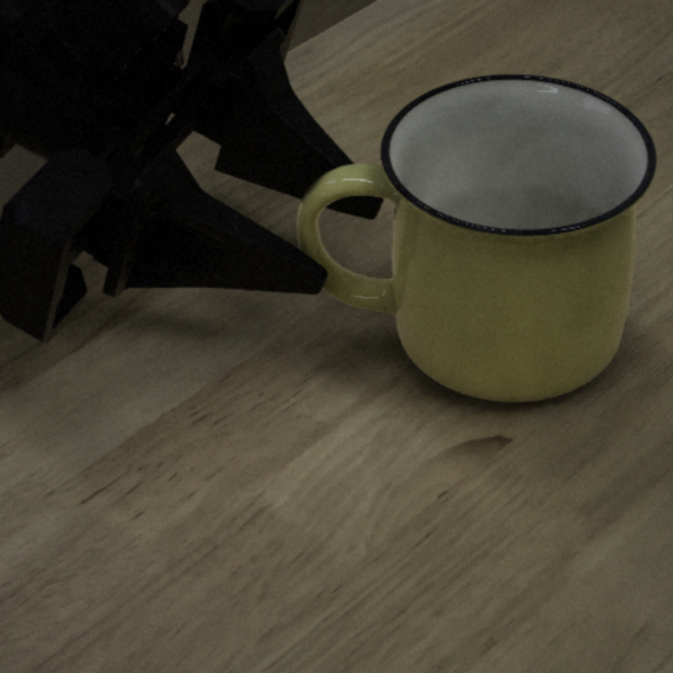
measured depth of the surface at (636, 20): 0.913 m.
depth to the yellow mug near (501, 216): 0.757 m.
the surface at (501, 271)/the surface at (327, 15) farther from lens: The surface at (327, 15).
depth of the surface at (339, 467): 0.693 m.
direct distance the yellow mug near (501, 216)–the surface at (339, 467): 0.129 m.
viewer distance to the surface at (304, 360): 0.736 m.
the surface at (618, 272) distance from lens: 0.690 m.
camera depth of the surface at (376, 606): 0.644 m.
